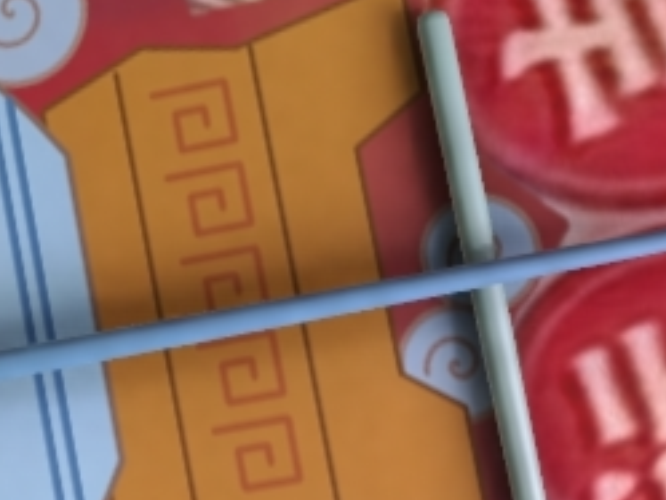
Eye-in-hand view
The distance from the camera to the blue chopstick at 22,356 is 21 cm.
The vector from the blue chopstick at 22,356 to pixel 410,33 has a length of 10 cm.
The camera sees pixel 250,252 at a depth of 22 cm.
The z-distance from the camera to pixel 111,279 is 22 cm.
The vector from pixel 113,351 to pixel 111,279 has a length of 2 cm.
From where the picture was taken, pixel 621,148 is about 21 cm away.
